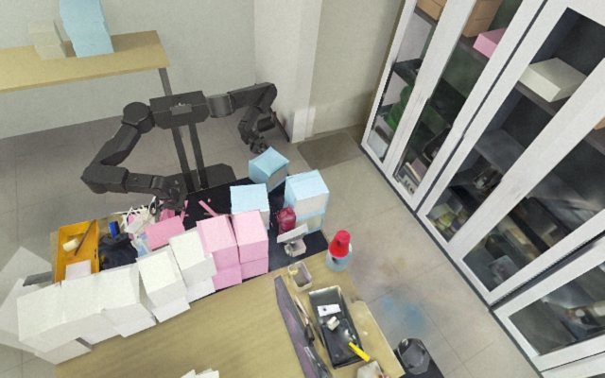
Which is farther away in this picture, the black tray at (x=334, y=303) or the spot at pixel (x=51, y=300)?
The black tray at (x=334, y=303)

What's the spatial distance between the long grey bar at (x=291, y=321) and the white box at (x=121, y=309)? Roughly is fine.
~0.7 meters

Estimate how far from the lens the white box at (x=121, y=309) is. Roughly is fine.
~1.2 meters

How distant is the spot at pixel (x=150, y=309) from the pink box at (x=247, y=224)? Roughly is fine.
~0.5 meters

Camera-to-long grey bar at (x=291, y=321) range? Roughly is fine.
~1.5 meters

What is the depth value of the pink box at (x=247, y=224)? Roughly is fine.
~1.4 meters

